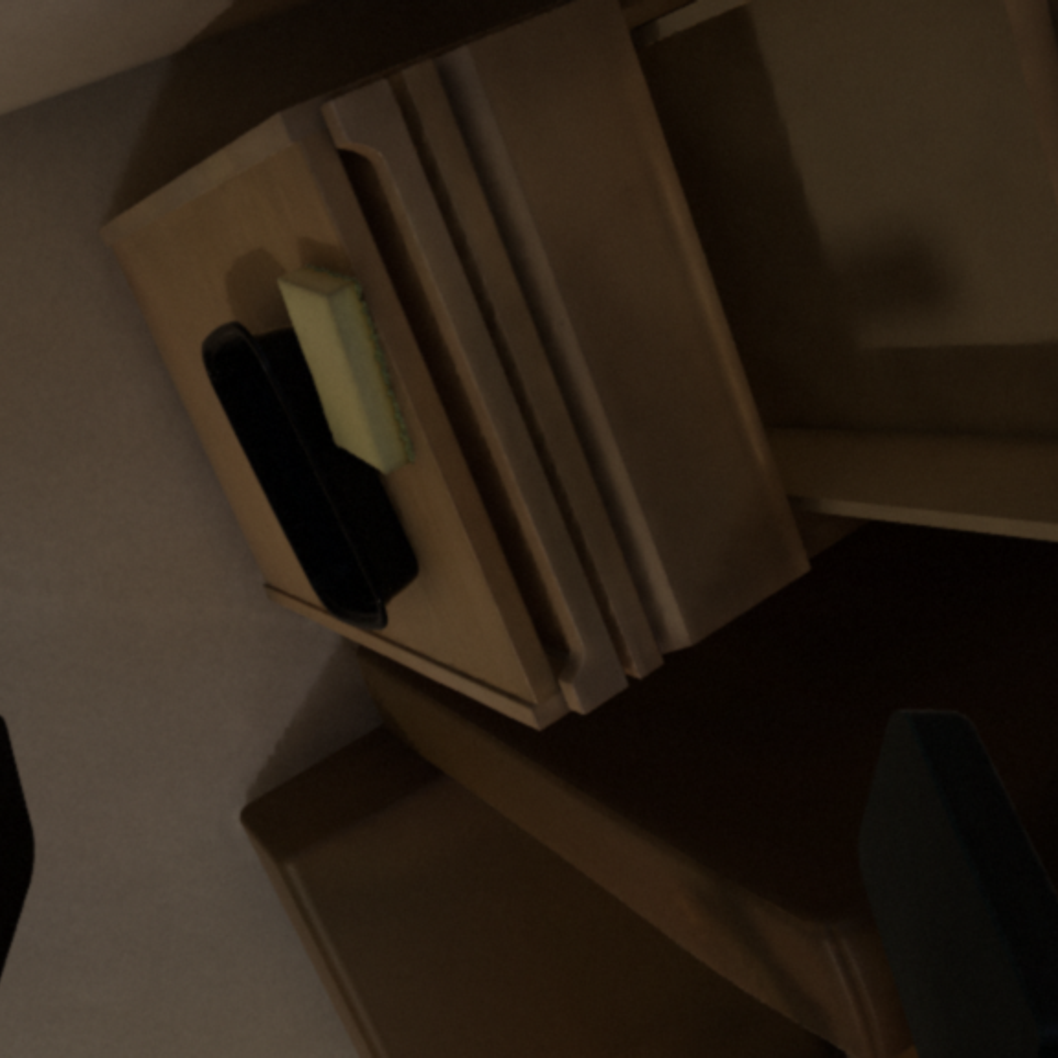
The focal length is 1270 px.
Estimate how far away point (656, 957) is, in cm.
130.6
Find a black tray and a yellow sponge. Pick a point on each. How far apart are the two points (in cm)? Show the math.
Black tray: pixel (348, 504), depth ≈ 80.4 cm
Yellow sponge: pixel (348, 348), depth ≈ 70.4 cm
Difference in the image plane ≈ 8.5 cm
Depth difference = 80.4 - 70.4 = 10.0 cm
Distance = √(difference in the image plane² + depth difference²) = √(8.5² + 10.0²) = 13.1 cm
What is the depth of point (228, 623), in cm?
126.5
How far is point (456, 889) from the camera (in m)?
1.22
